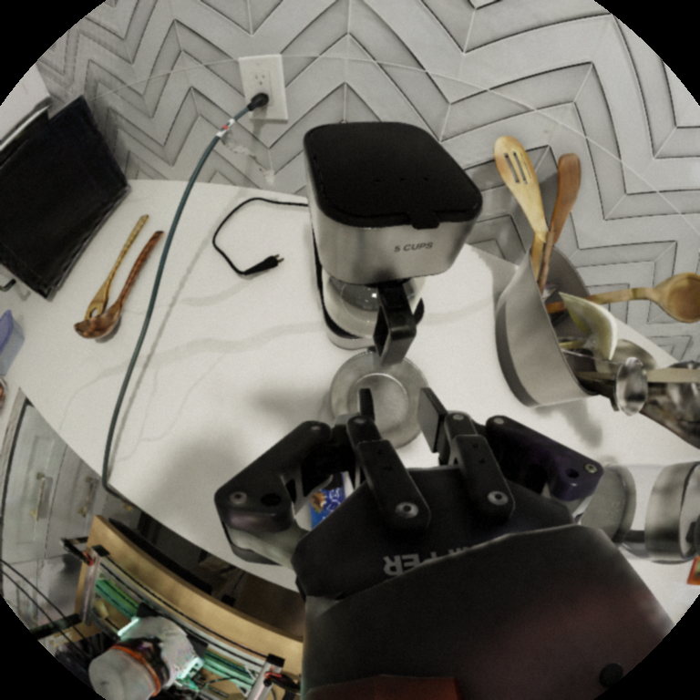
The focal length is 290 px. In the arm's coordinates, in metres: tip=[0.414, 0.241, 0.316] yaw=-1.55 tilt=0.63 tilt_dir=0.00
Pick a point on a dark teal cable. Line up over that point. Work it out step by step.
Dark teal cable: at (223, 136)
Where the gripper would land: (363, 434)
Offset right in the picture ≈ -0.208 m
Offset up in the picture ≈ 0.377 m
Picture right, in the arm's axes = (cos(yaw), sin(yaw)) = (cos(-1.55), sin(-1.55)) = (0.021, -1.000)
Picture up, in the arm's axes = (-sin(yaw), cos(yaw)) = (1.000, 0.021)
Move = offset right × picture right + offset up × picture up = -0.208 × (0.021, -1.000) + 0.377 × (1.000, 0.021) = (0.373, 0.216) m
Target = tip + move = (0.414, 0.241) + (0.373, 0.216) = (0.787, 0.457) m
Distance to move = √(0.373² + 0.216²) = 0.431 m
Lined up before moving (within 0.02 m)? 0.431 ≥ 0.02, so no
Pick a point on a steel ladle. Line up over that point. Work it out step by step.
Steel ladle: at (635, 375)
Where the gripper would land: (363, 434)
Offset right in the picture ≈ 0.281 m
Offset up in the picture ≈ 0.017 m
Picture right, in the arm's axes = (cos(yaw), sin(yaw)) = (cos(-1.55), sin(-1.55)) = (0.021, -1.000)
Picture up, in the arm's axes = (-sin(yaw), cos(yaw)) = (1.000, 0.021)
Move = offset right × picture right + offset up × picture up = 0.281 × (0.021, -1.000) + 0.017 × (1.000, 0.021) = (0.023, -0.281) m
Target = tip + move = (0.414, 0.241) + (0.023, -0.281) = (0.437, -0.040) m
Distance to move = √(0.023² + (-0.281)²) = 0.282 m
Lined up before moving (within 0.02 m)? 0.282 ≥ 0.02, so no
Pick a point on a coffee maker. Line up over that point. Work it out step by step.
Coffee maker: at (337, 171)
Where the gripper would land: (363, 434)
Offset right in the picture ≈ -0.035 m
Offset up in the picture ≈ 0.172 m
Picture right, in the arm's axes = (cos(yaw), sin(yaw)) = (cos(-1.55), sin(-1.55)) = (0.021, -1.000)
Picture up, in the arm's axes = (-sin(yaw), cos(yaw)) = (1.000, 0.021)
Move = offset right × picture right + offset up × picture up = -0.035 × (0.021, -1.000) + 0.172 × (1.000, 0.021) = (0.171, 0.039) m
Target = tip + move = (0.414, 0.241) + (0.171, 0.039) = (0.585, 0.280) m
Distance to move = √(0.171² + 0.039²) = 0.175 m
Lined up before moving (within 0.02 m)? 0.175 ≥ 0.02, so no
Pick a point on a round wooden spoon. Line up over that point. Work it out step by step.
Round wooden spoon: at (674, 297)
Where the gripper would land: (363, 434)
Offset right in the picture ≈ 0.379 m
Offset up in the picture ≈ 0.101 m
Picture right, in the arm's axes = (cos(yaw), sin(yaw)) = (cos(-1.55), sin(-1.55)) = (0.021, -1.000)
Picture up, in the arm's axes = (-sin(yaw), cos(yaw)) = (1.000, 0.021)
Move = offset right × picture right + offset up × picture up = 0.379 × (0.021, -1.000) + 0.101 × (1.000, 0.021) = (0.109, -0.377) m
Target = tip + move = (0.414, 0.241) + (0.109, -0.377) = (0.523, -0.136) m
Distance to move = √(0.109² + (-0.377)²) = 0.392 m
Lined up before moving (within 0.02 m)? 0.392 ≥ 0.02, so no
